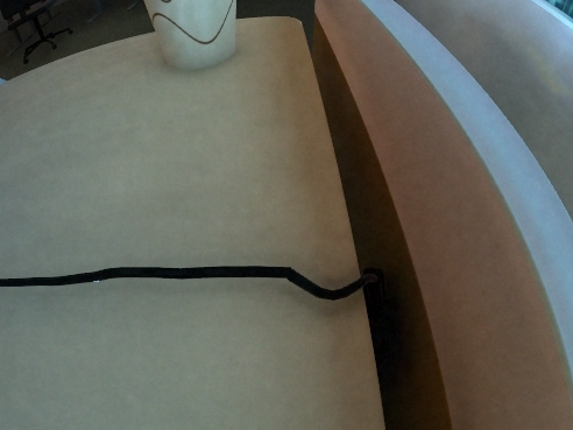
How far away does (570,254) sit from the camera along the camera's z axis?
61 millimetres

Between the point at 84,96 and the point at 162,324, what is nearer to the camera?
the point at 162,324

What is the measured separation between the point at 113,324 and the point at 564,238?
0.168 meters

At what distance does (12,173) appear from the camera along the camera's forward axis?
0.183 metres

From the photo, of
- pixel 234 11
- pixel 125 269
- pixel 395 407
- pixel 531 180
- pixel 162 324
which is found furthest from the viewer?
pixel 234 11

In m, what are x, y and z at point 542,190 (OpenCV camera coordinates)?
(0.077, -0.009, 0.074)

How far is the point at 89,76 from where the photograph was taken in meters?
0.257

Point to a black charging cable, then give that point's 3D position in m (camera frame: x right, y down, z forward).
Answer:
(136, 272), at (-0.051, 0.019, 0.099)

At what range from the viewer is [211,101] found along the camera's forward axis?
0.686ft

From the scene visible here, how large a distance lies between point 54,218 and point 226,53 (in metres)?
0.184

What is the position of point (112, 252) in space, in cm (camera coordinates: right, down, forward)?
(-8.7, 1.7, 14.1)

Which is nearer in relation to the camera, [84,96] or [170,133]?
[170,133]

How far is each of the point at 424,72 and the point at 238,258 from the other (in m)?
0.111

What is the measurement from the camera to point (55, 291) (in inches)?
5.05

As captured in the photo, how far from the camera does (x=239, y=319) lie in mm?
122

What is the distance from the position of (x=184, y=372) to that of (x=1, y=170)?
0.231m

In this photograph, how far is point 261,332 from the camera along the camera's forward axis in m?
0.119

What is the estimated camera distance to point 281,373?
4.29 inches
